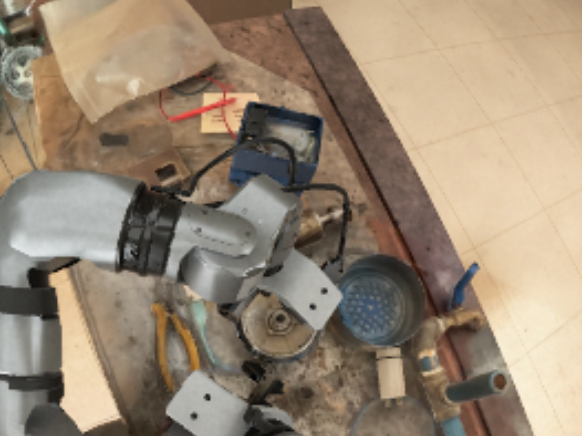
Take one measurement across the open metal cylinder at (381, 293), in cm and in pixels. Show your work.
Actual size: about 13.1 cm
Endpoints: (370, 351), (389, 256)
Size in the image = sqrt((389 - 370)^2 + (351 - 256)^2) = 97 px
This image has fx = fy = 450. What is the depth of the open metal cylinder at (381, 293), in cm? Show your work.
Distance from the camera = focal length * actual size / size in the image = 450 * 13.1 / 97 = 60.8 cm
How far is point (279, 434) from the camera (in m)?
0.337
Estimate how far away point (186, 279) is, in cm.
31.8
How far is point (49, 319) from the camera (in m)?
0.284
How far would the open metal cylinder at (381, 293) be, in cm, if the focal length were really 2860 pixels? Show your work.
Distance from the camera = focal length * actual size / size in the image = 2860 * 13.1 / 97 = 386.2 cm
